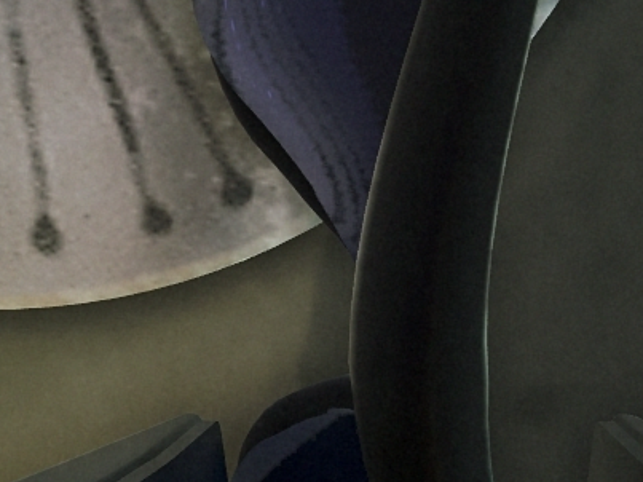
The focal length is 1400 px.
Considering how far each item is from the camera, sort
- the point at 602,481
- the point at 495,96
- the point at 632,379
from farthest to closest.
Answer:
the point at 632,379
the point at 602,481
the point at 495,96

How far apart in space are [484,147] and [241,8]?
0.086 feet

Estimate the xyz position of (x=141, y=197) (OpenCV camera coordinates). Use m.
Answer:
(-0.013, -0.003, 0.106)

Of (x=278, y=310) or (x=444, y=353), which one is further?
(x=278, y=310)

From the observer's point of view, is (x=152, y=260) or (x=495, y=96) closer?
(x=495, y=96)

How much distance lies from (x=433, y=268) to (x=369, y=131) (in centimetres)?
1.1

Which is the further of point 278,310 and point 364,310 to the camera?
point 278,310

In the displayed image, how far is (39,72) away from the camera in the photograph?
0.345ft

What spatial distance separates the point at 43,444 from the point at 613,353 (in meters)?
0.047

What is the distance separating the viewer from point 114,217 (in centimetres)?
10.6

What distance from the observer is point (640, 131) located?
0.361 feet

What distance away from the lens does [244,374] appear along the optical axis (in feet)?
0.377

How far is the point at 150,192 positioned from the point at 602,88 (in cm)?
3.6

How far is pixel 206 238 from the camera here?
0.106 metres

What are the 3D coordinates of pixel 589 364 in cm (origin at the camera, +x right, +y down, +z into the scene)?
(2.2, 1.0, 11.3)

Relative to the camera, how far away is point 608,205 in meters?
0.111

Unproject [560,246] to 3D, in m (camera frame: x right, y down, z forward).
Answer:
(0.019, 0.000, 0.112)

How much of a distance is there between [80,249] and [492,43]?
5.0 centimetres

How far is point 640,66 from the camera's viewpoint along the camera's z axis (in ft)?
0.359

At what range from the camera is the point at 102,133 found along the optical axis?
4.15 inches

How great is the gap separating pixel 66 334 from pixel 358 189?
0.152ft

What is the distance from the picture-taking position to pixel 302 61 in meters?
0.080

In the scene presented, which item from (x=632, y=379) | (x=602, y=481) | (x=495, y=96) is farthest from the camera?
(x=632, y=379)
